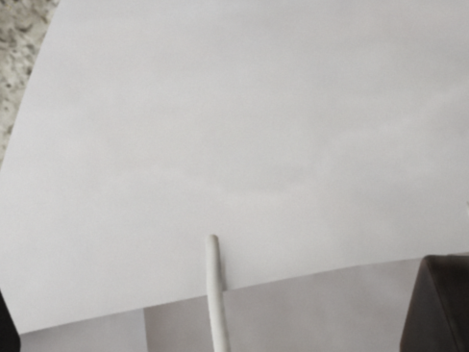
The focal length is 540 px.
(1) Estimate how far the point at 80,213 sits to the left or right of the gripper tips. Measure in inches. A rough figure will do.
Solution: Left by 2 in
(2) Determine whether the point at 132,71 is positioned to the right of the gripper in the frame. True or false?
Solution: False
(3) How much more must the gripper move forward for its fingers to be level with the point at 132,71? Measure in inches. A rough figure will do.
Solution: 6 in
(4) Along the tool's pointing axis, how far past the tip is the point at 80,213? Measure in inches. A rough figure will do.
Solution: 3 in
